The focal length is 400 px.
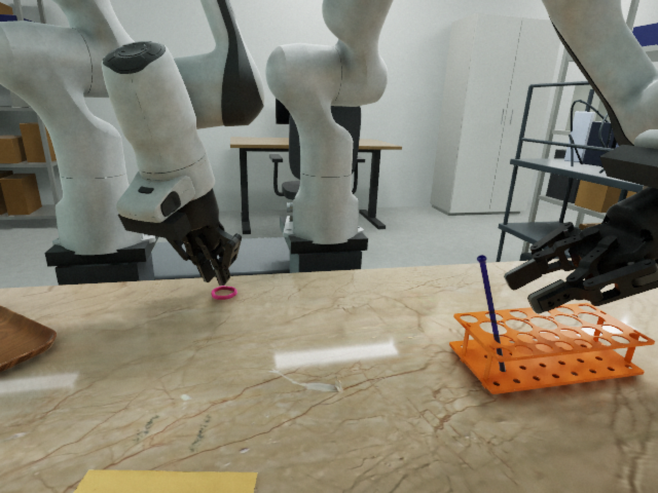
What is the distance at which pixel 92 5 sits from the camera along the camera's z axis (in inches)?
25.34

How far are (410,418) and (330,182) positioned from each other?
0.52m

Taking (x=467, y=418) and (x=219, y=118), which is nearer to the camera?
(x=467, y=418)

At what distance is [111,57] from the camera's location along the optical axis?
17.05 inches

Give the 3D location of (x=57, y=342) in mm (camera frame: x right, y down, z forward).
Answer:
(-349, 123, 510)

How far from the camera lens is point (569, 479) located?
34.5cm

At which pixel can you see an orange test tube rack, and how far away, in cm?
(522, 349), 51.1 cm

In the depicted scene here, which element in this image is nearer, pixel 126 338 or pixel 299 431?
pixel 299 431

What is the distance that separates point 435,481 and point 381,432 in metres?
0.07

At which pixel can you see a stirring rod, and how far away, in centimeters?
[491,309], 43.9 centimeters

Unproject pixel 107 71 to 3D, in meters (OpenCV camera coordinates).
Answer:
(-0.239, -0.189, 0.429)

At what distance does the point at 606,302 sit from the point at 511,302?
29.3 cm

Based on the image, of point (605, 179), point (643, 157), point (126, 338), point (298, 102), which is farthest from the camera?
point (605, 179)

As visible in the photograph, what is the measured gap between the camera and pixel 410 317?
1.972 ft

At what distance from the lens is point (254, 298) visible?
0.64m

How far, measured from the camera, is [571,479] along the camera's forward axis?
345mm

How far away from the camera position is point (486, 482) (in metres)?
0.34

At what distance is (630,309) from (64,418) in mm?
799

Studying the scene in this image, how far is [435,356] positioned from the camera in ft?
1.67
